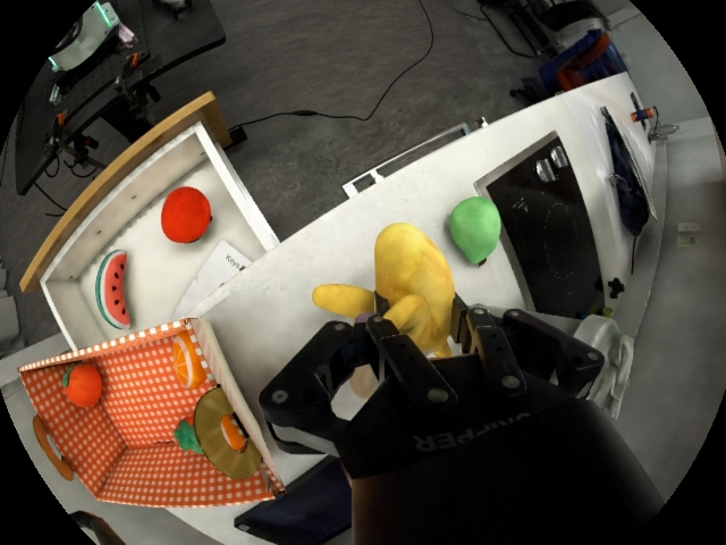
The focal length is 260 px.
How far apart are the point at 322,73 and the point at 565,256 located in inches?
53.41

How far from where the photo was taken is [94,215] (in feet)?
0.753

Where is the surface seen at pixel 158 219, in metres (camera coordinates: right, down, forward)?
(-0.343, -0.088, 0.341)

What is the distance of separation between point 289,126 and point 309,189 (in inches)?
12.95

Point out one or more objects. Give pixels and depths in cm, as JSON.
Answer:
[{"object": "green plush toy", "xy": [474, 232], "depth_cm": 26.7}, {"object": "red plush toy", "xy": [185, 225], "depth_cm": 29.3}, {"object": "dark blue cloth", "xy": [631, 211], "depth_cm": 46.4}, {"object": "oven door", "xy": [346, 186], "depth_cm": 56.4}, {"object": "banana plush toy", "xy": [406, 281], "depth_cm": 14.2}, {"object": "checkered basket", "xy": [129, 439], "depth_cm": 19.8}]

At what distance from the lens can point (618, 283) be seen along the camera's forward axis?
17.76 inches

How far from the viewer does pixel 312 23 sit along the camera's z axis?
1.032 meters

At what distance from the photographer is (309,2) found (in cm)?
100.6

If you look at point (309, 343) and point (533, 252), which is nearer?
point (309, 343)

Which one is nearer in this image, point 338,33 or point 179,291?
point 179,291

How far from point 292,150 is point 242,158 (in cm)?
23.1

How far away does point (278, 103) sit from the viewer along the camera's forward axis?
103.6 centimetres

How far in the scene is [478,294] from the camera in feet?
1.098

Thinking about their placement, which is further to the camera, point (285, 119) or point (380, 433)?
point (285, 119)

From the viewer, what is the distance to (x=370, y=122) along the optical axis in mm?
1177

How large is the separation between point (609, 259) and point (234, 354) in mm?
850

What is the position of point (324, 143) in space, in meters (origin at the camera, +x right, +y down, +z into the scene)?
(-0.178, -0.602, 1.119)

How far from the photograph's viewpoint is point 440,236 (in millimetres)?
311
